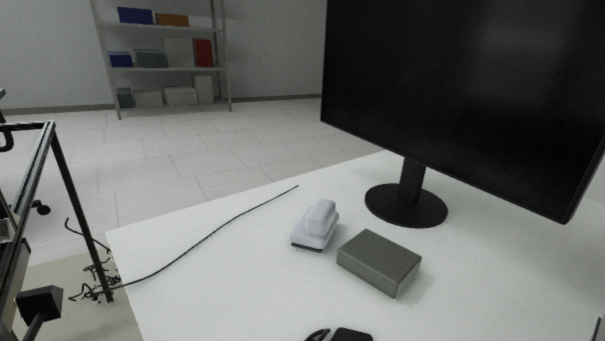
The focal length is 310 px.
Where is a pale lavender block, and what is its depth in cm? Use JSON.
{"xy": [314, 229], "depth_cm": 55.2}
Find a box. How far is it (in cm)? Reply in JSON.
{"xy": [354, 256], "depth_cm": 51.7}
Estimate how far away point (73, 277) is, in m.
1.386
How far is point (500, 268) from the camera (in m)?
0.574
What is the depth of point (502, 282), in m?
0.541
